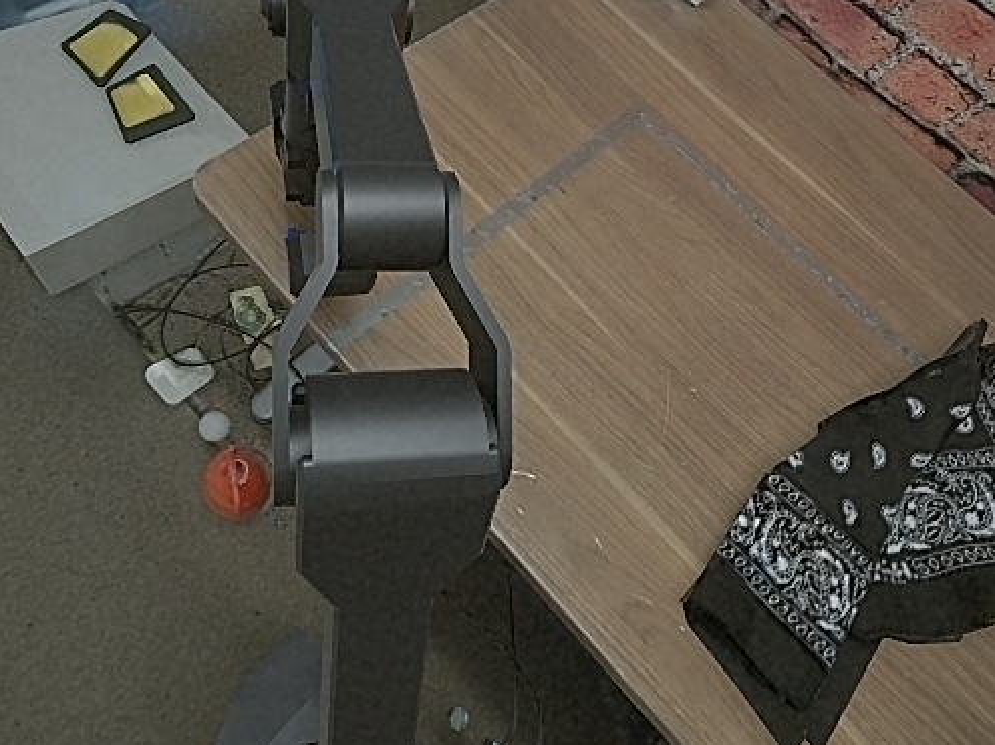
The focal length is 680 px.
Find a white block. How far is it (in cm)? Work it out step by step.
Position in the image: (23, 103)
Edges: (16, 26), (166, 239)
Span in the image = √((166 − 16)² + (239 − 26)²) = 261 px
True span ≈ 55.0 cm
Distance = focal length × true span / span in the image = 680 × 55.0 / 261 = 143.3 cm
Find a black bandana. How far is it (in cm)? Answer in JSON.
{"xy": [786, 601], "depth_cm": 57.4}
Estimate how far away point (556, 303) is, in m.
0.664
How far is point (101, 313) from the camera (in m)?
1.443
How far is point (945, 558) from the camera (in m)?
0.617
